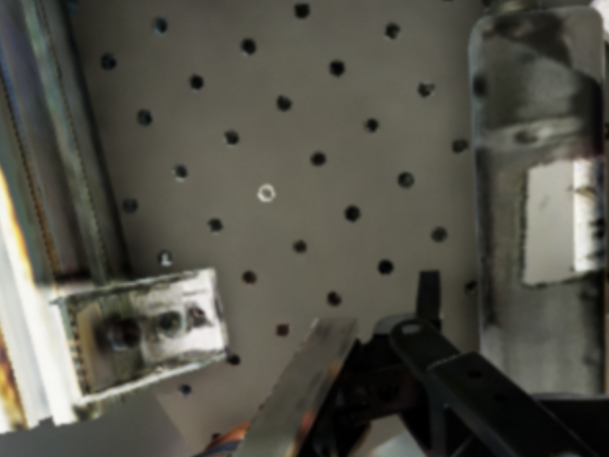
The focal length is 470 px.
How far away from the viewer does the surface at 188,241 sit? Answer: Close to 8 inches.
What is the depth value of the surface at 284,151? Answer: About 8 inches from the camera.
Of the surface at 256,34 and the surface at 496,55, which is a longer way from the camera? Answer: The surface at 256,34, I'd say.
does the surface at 176,18 sit further than 20 inches away from the lens
True or false? Answer: False.
What is the distance between the camera and the surface at 336,151? Answer: Depth: 8 inches.
